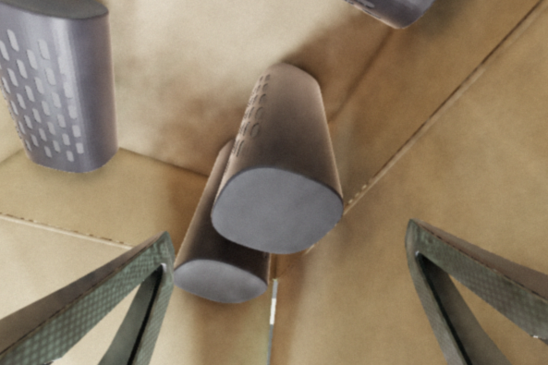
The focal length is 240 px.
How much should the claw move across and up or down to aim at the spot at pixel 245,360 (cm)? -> Move 4.3 centimeters to the left and 26.1 centimeters down to align with the spot at pixel 245,360.
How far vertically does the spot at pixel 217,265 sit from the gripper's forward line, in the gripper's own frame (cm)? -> About 12.1 centimeters down.
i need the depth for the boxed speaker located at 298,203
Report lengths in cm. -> 16.6 centimeters, roughly.
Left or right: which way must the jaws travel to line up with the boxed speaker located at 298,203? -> That's right.
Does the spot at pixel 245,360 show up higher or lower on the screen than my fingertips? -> In the picture, the spot at pixel 245,360 appears lower than the fingertips.
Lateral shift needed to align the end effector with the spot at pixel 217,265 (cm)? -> Roughly 6.2 centimeters to the left.
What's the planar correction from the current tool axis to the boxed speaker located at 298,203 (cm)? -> To center the boxed speaker located at 298,203 on the tool axis, the gripper moves 1.1 centimeters to the right and 3.0 centimeters down.
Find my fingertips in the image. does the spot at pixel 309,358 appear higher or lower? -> The spot at pixel 309,358 is lower in the image.
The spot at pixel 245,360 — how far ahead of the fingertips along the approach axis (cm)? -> The spot at pixel 245,360: 7.8 centimeters.
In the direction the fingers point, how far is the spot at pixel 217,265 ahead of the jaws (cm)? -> The spot at pixel 217,265: 9.0 centimeters.
